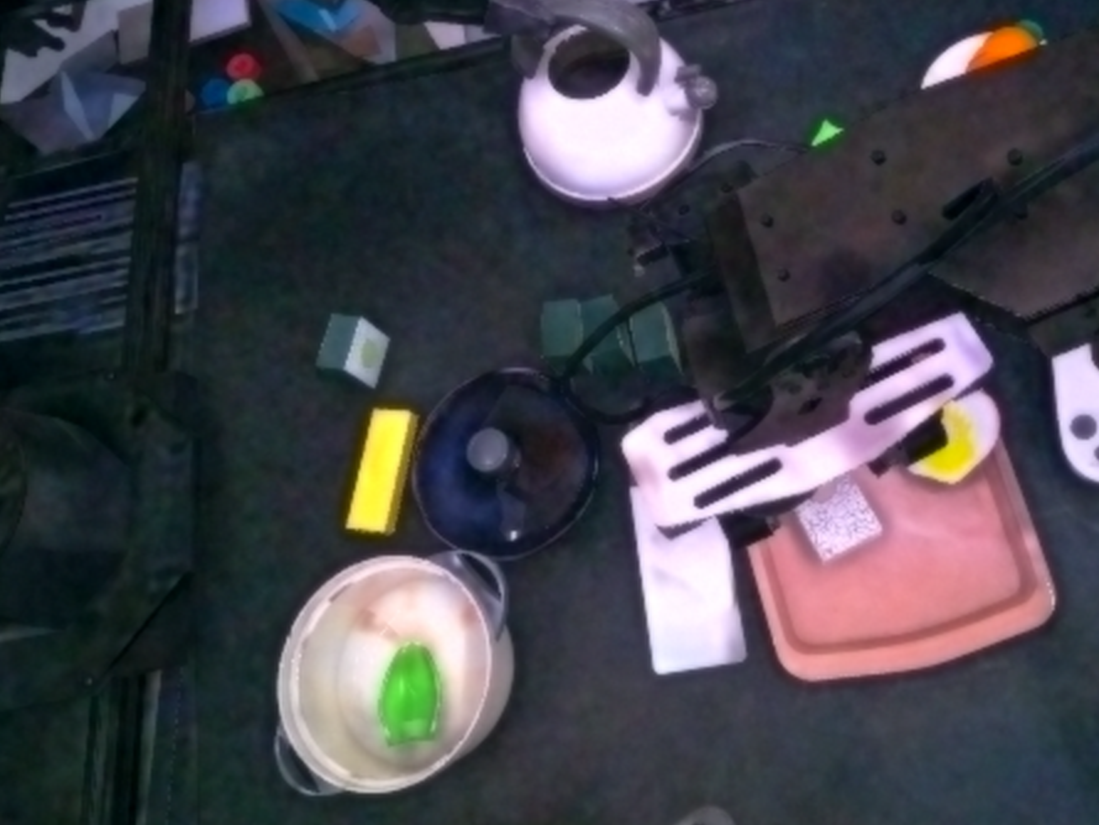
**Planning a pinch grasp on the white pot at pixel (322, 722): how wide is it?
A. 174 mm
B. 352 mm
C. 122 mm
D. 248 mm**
C

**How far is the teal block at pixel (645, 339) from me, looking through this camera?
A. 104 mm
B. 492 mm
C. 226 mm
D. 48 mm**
B

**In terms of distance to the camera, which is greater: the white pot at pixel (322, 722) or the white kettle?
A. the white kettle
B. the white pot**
A

